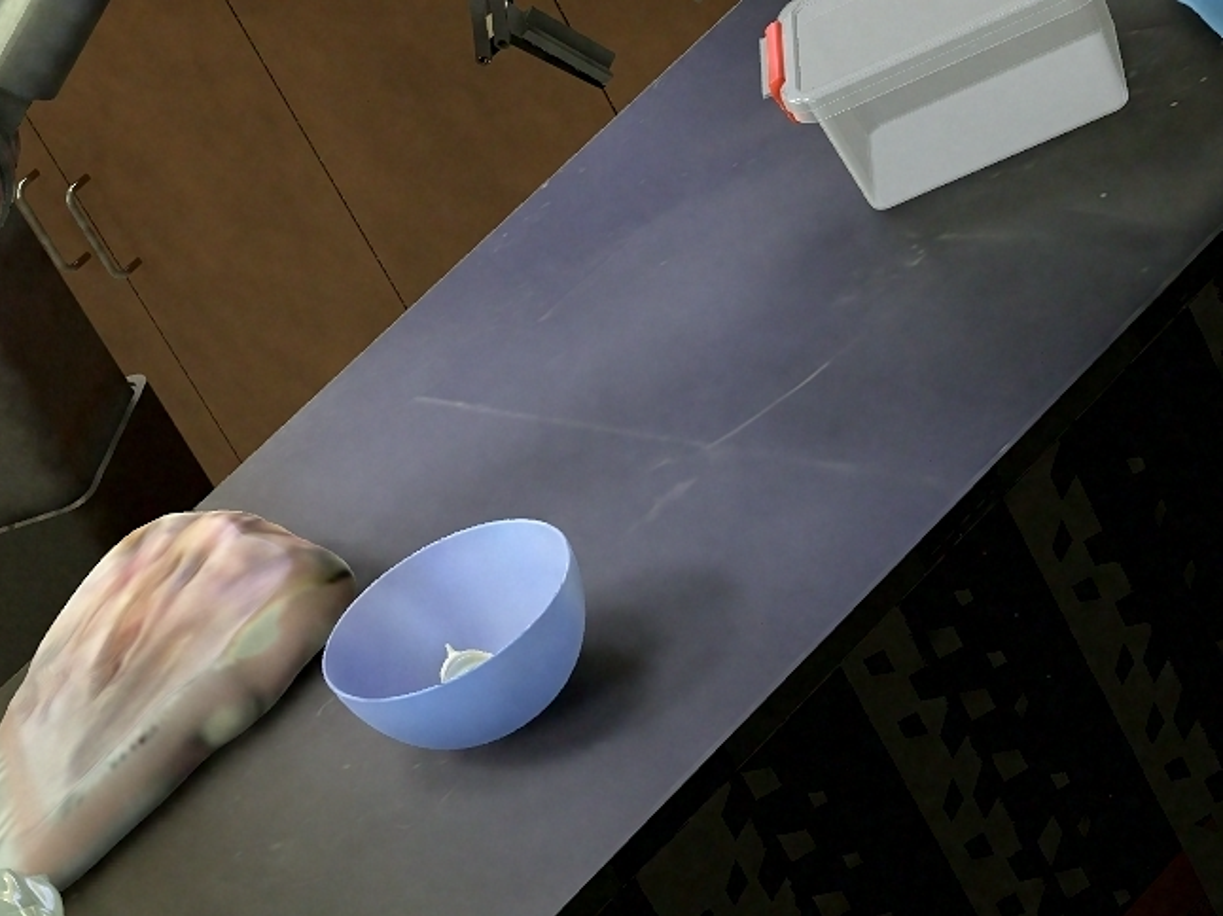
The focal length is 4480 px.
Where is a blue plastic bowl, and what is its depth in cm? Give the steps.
Location: (394, 646)
Edge pixels: (343, 702), (582, 582)
Size in pixels = √((582 - 343)² + (702 - 582)²) = 267 px
True size ≈ 14.3 cm
Depth = focal length × true size / size in pixels = 4480 × 14.3 / 267 = 239.9 cm
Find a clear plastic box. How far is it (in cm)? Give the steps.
Location: (930, 146)
Edge pixels: (791, 118), (1128, 94)
Size in pixels = √((1128 - 791)² + (118 - 94)²) = 338 px
True size ≈ 19.9 cm
Depth = focal length × true size / size in pixels = 4480 × 19.9 / 338 = 263.8 cm
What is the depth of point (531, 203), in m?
2.939
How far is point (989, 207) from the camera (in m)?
2.637
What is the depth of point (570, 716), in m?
2.411
